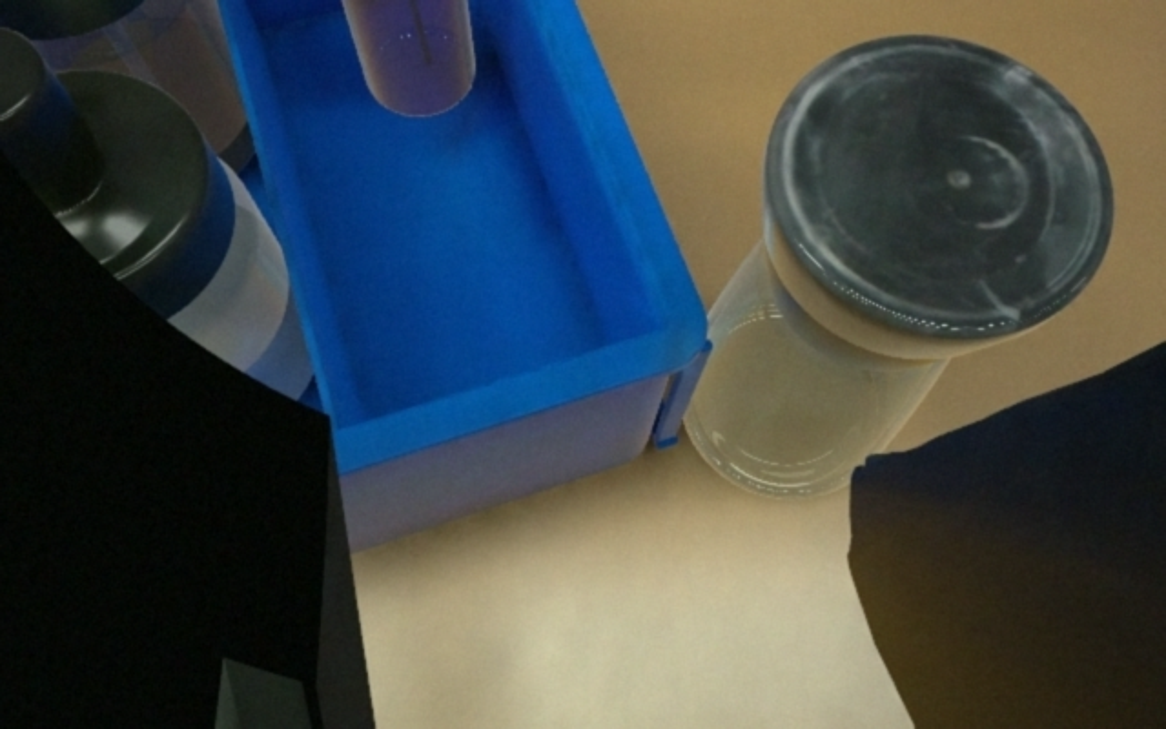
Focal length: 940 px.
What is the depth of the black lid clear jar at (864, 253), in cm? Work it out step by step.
Actual span: about 5.2 cm
Edge pixels: (768, 134), (950, 358)
Span in pixels = sqrt((950 - 768)^2 + (358 - 134)^2) = 289 px
Distance = focal length * actual span / span in pixels = 940 * 5.2 / 289 = 16.9 cm
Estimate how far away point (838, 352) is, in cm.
19.4
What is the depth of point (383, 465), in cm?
20.2
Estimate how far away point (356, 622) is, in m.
0.02
